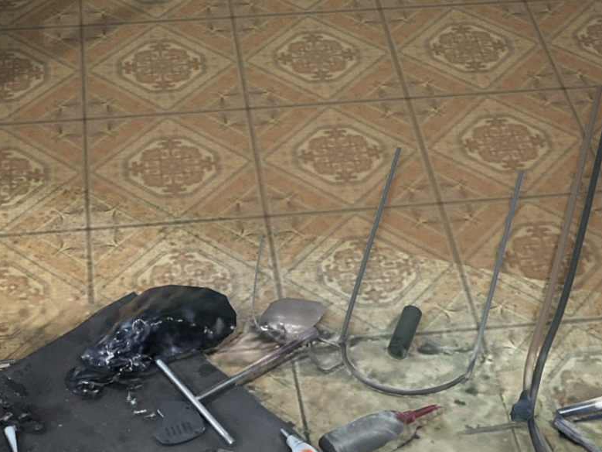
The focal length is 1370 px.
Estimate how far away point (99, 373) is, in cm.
203.4
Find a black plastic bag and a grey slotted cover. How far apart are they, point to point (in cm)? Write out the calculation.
Black plastic bag: at (153, 311), depth ≈ 205.1 cm
Grey slotted cover: at (188, 419), depth ≈ 198.0 cm
Difference in the image plane ≈ 16.7 cm
Depth difference = 205.1 - 198.0 = 7.1 cm
Total distance = √(difference in the image plane² + depth difference²) = √(16.7² + 7.1²) = 18.1 cm
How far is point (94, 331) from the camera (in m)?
2.105
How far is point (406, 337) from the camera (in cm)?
208.9
